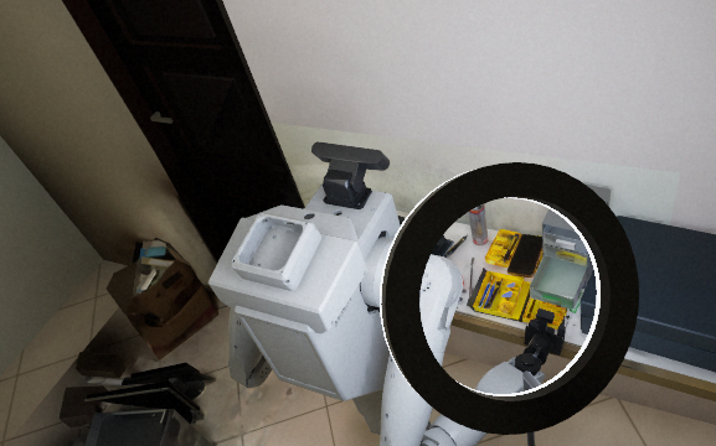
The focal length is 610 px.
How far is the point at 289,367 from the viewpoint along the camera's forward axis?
1.322 metres

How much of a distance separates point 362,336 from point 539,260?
0.807 m

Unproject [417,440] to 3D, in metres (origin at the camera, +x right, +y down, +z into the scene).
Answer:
(0.124, 0.455, 1.253)

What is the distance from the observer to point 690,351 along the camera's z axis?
1.507 meters

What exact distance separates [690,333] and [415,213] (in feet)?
3.574

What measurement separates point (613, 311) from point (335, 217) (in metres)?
0.598

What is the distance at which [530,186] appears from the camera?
2.482 ft

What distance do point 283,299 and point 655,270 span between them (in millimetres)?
1063

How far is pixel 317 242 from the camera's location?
1159 mm

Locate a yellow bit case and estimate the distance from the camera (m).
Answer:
[498,258], 1.939 m

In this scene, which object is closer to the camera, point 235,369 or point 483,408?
point 483,408

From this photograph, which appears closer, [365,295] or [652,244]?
[365,295]

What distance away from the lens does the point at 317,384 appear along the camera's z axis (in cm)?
132.7

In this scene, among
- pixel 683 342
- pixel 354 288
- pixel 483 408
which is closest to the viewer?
pixel 483 408

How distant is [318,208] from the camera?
1363mm

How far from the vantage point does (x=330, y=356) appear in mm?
1223

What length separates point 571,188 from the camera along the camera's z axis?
2.514 feet

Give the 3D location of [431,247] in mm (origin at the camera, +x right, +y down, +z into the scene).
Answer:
(88, 29, 734)
